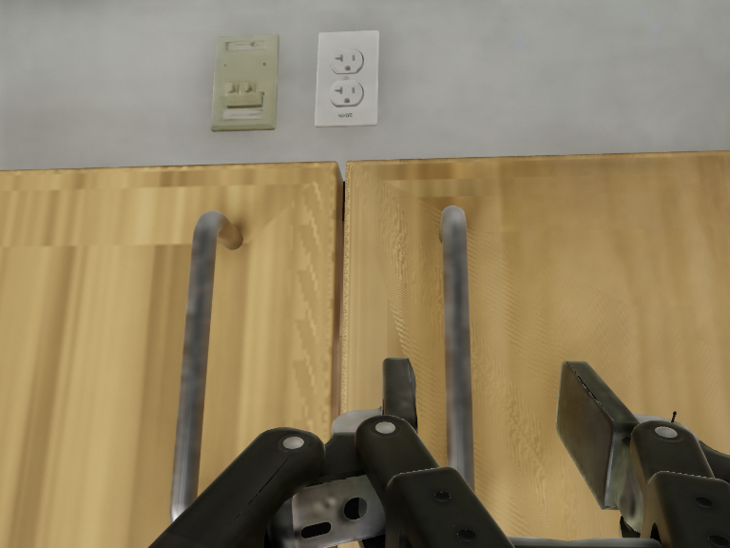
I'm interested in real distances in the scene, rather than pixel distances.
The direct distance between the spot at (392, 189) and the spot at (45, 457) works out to 16.1 centimetres.
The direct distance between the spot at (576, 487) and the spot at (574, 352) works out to 4.5 centimetres.
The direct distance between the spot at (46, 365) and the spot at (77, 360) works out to 1.2 centimetres.
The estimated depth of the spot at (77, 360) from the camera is 22.8 centimetres.
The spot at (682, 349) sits 20.9 centimetres from the camera.
